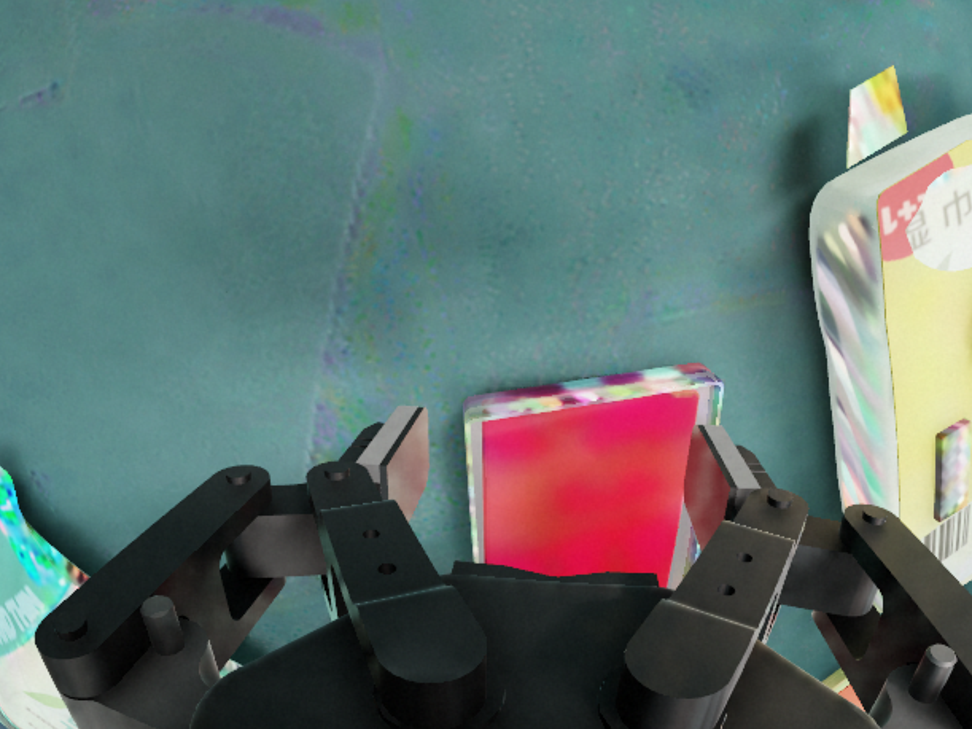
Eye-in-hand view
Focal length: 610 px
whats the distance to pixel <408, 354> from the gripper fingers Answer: 63 millimeters
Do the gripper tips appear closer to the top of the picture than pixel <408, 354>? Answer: no
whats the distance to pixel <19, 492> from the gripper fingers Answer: 219 millimeters
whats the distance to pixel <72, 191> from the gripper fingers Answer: 175 millimeters
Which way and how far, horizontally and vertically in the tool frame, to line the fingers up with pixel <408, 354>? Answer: 48 millimeters left and 14 millimeters up
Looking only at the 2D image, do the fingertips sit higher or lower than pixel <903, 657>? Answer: higher
